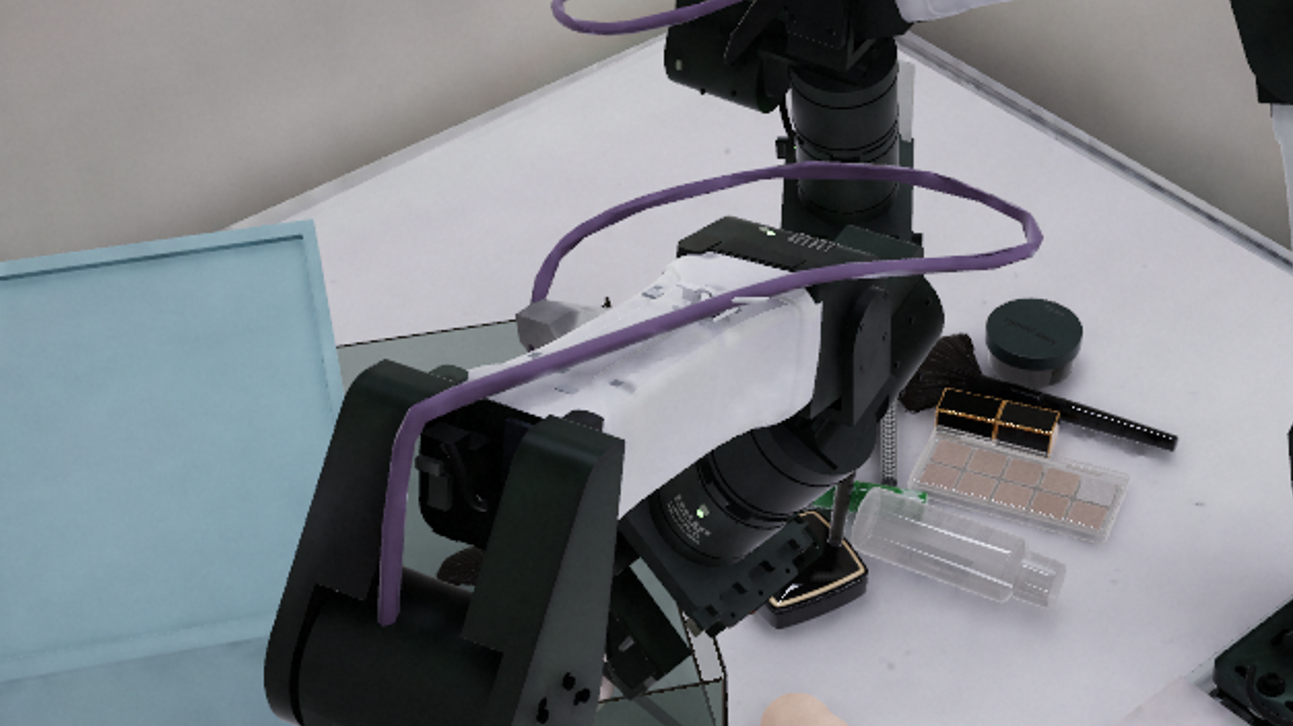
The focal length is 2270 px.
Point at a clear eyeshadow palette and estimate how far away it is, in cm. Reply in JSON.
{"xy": [1048, 504], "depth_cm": 135.6}
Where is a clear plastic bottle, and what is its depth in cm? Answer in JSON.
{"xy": [912, 529], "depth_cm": 130.5}
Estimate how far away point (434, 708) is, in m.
0.705
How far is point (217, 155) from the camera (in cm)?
154.6
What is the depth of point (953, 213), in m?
1.584
